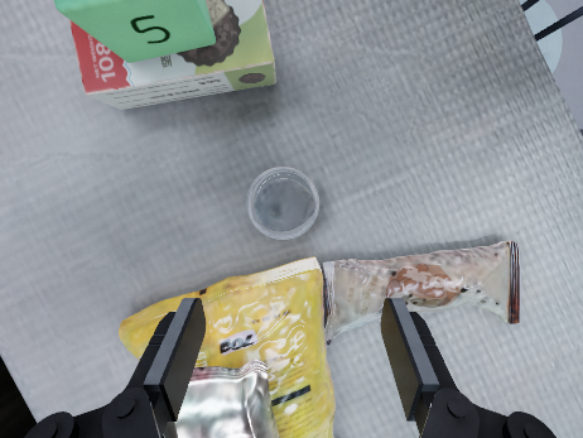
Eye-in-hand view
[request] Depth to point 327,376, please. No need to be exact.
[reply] The camera is 10 in from point 327,376.
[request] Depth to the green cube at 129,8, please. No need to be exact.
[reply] The camera is 6 in from the green cube at 129,8.
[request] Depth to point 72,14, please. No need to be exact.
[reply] The camera is 6 in from point 72,14.
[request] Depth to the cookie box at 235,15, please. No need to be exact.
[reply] The camera is 8 in from the cookie box at 235,15.
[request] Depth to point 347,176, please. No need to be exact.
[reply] The camera is 11 in from point 347,176.
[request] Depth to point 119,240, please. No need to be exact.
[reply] The camera is 11 in from point 119,240.
